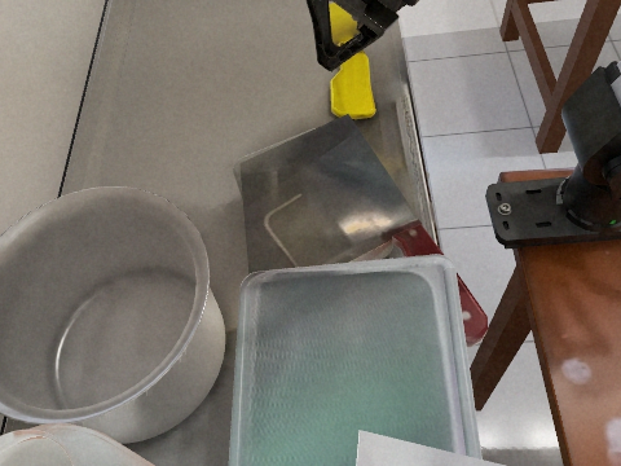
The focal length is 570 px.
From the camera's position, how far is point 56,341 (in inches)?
20.40

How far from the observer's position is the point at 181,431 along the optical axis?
47.3 cm

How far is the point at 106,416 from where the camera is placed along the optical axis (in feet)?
1.285

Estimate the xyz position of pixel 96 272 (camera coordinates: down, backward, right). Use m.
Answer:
(0.037, -0.530, -0.202)

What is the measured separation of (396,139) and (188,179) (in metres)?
0.227

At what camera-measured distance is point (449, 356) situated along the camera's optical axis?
0.383 m

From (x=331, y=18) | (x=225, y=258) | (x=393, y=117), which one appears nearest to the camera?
(x=225, y=258)

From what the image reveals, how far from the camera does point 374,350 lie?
0.390 m

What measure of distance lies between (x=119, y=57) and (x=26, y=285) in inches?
14.79

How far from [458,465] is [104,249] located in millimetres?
380

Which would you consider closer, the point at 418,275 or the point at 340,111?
the point at 418,275

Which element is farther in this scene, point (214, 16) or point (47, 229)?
point (214, 16)

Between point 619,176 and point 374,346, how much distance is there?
246 mm

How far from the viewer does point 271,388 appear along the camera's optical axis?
0.381m

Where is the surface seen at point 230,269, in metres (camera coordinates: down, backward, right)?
(0.036, -0.551, -0.077)

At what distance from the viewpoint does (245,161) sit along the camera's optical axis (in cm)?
54.5

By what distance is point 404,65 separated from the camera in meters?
0.666
